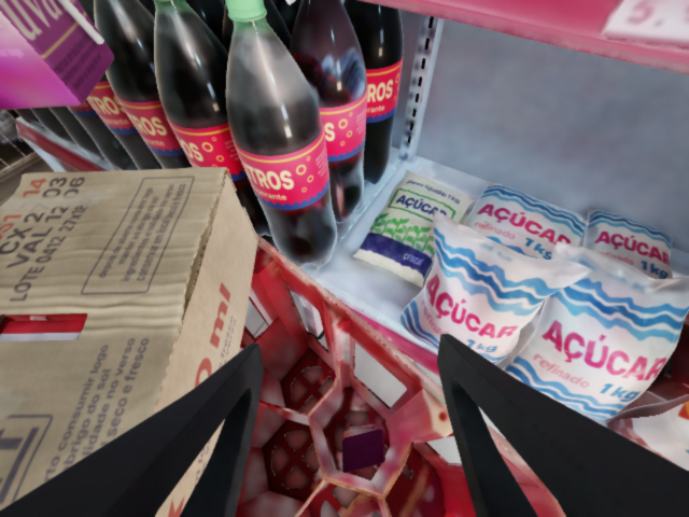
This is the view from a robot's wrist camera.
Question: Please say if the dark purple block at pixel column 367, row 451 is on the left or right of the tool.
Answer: right

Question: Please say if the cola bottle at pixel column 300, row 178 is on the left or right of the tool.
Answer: left

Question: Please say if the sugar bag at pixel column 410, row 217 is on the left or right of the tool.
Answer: right

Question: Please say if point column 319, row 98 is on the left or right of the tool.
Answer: left

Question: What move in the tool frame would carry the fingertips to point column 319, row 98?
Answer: 1.2 inches left, 3.4 inches up, 12.0 inches forward.

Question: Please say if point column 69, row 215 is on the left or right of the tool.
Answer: left

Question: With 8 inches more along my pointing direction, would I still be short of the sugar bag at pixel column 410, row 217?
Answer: Yes.

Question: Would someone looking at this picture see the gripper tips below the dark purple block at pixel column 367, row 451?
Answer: No.

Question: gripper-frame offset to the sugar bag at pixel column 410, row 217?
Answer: 4.2 inches right, 3.2 inches down, 14.9 inches forward.

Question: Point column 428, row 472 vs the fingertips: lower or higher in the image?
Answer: Lower.

